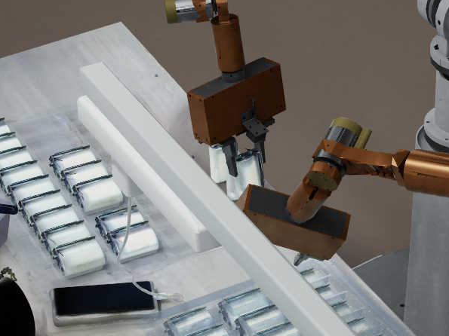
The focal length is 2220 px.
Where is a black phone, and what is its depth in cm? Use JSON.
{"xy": [87, 302], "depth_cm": 340.1}
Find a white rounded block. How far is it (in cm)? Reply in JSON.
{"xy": [84, 189], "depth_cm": 362.3}
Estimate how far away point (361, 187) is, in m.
5.00
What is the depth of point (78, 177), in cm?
365.4
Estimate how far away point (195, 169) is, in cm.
232.3
